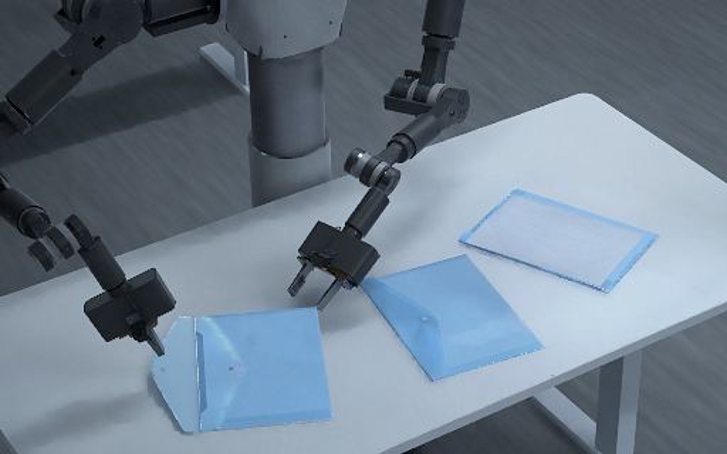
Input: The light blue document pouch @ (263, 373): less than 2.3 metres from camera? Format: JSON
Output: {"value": false}
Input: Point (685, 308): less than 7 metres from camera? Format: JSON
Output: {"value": true}
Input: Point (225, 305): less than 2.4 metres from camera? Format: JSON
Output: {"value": false}
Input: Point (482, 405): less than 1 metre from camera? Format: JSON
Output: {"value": false}
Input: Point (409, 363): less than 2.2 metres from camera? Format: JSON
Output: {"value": false}
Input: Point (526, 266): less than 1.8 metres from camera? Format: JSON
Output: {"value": false}
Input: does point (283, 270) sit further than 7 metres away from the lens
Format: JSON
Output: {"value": false}
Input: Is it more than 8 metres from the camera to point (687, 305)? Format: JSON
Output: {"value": false}
